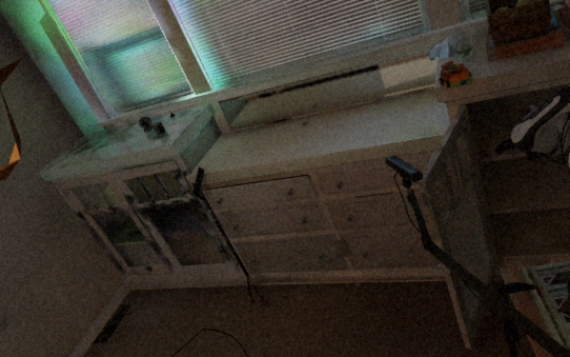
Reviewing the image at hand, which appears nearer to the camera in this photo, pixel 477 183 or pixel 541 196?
pixel 477 183

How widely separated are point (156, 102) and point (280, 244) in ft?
3.84

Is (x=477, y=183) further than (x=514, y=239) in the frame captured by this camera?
No

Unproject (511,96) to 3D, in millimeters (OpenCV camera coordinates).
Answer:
(1056, -382, 2107)

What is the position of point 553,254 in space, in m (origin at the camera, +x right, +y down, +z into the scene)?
(1.223, 0.344, 2.068)

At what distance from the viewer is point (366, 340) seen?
219.3cm

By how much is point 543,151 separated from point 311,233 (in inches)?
48.66

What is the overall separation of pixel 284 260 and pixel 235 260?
343 mm

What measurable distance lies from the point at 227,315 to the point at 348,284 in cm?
75.8

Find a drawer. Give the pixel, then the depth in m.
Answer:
[252, 226], 2.525 m

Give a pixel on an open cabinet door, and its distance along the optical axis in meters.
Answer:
(466,239), 1.820 meters

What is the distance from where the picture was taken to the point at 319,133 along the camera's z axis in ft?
7.41

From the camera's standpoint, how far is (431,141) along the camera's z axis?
1.86 m

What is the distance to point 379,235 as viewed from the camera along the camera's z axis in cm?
227.7

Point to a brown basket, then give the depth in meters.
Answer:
(509, 30), 1.625 meters

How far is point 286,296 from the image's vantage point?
2.65 meters

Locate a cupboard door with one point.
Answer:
(148, 190)

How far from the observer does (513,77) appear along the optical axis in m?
1.61

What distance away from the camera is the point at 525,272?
1263 mm

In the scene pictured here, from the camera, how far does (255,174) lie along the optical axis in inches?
89.31

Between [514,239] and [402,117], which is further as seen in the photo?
[514,239]
